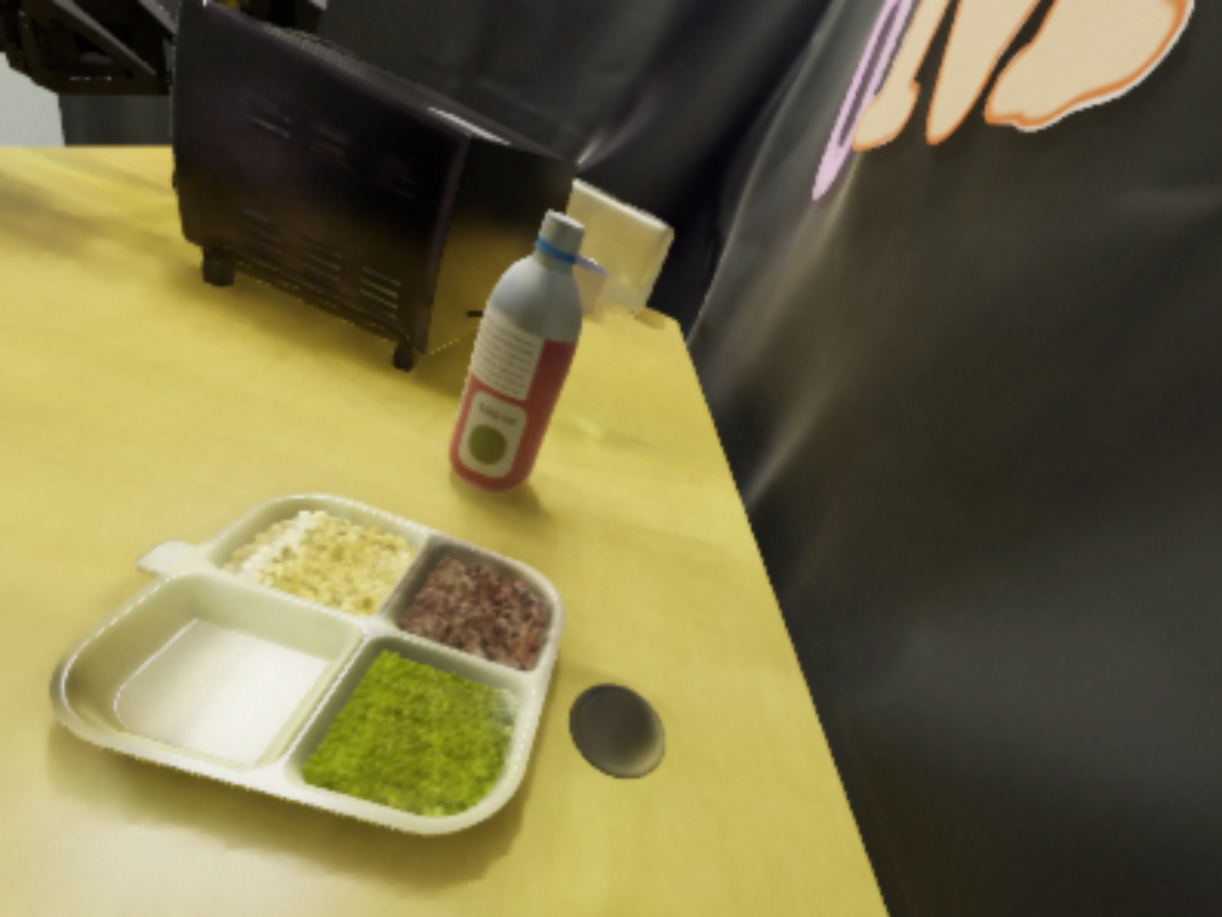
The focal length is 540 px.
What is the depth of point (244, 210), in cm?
45.3
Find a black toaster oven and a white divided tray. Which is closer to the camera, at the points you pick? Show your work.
Black toaster oven: pixel (346, 161), depth ≈ 42.6 cm
White divided tray: pixel (358, 626), depth ≈ 25.7 cm
Compare the depths: 25.7 < 42.6
Closer: white divided tray
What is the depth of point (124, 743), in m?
0.185
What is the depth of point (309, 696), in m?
0.239
